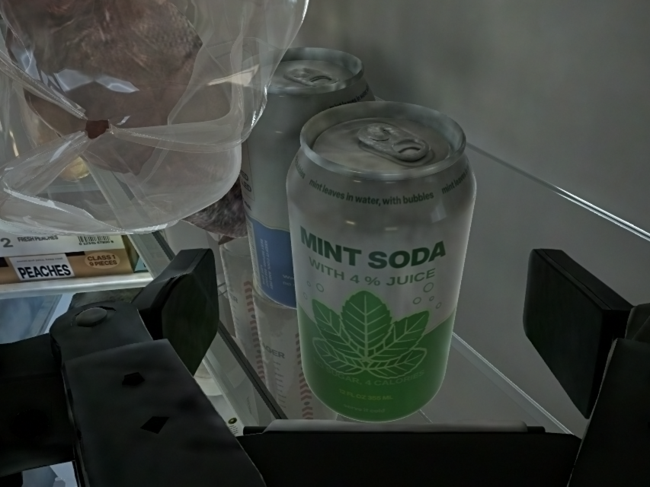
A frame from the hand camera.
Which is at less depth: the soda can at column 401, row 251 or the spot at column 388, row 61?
The soda can at column 401, row 251.
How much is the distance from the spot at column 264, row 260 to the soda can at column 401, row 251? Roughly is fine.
4 inches.
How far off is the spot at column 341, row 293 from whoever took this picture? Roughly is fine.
7 inches.
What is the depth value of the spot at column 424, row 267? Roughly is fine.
6 inches.
